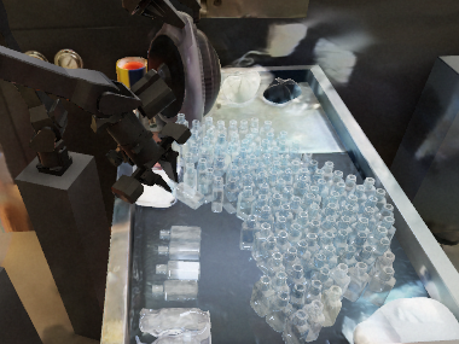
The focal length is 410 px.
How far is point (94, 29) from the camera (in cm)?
118.5
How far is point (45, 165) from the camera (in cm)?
97.6
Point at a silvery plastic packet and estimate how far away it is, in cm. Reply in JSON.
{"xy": [186, 318], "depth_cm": 67.1}
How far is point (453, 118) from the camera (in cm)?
124.7
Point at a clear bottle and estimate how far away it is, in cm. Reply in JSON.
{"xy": [178, 192], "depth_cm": 81.6}
